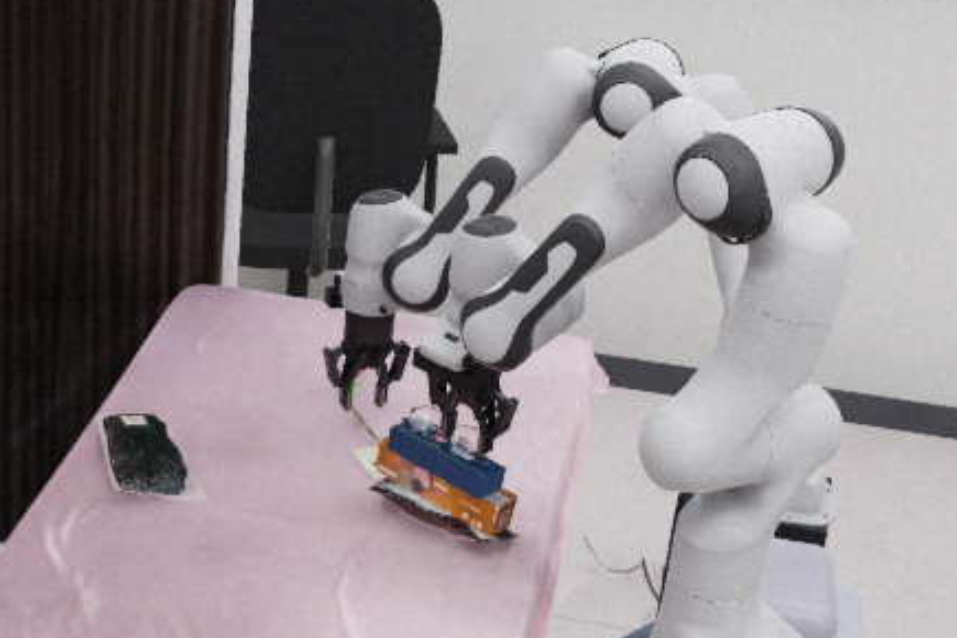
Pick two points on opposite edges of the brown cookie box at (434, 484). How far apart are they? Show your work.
True size: about 21.5 cm
Endpoints: (376, 458), (511, 519)
Apparent size = sqrt((511 - 376)^2 + (519 - 458)^2) = 148 px
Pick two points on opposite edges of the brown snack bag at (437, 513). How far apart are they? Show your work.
True size: about 20.2 cm
Endpoints: (372, 486), (500, 540)
Apparent size = sqrt((500 - 372)^2 + (540 - 486)^2) = 139 px
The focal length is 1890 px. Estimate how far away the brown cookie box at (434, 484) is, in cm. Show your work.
Depth = focal length * true size / apparent size = 1890 * 21.5 / 148 = 274.6 cm
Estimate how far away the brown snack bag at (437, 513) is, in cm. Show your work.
Depth = focal length * true size / apparent size = 1890 * 20.2 / 139 = 274.7 cm
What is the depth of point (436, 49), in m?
3.996
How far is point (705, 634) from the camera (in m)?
2.234
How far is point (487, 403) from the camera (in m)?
2.490
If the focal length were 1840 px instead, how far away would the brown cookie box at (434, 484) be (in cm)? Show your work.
Depth = focal length * true size / apparent size = 1840 * 21.5 / 148 = 267.3 cm
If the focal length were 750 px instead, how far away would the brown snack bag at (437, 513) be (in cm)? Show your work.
Depth = focal length * true size / apparent size = 750 * 20.2 / 139 = 109.0 cm
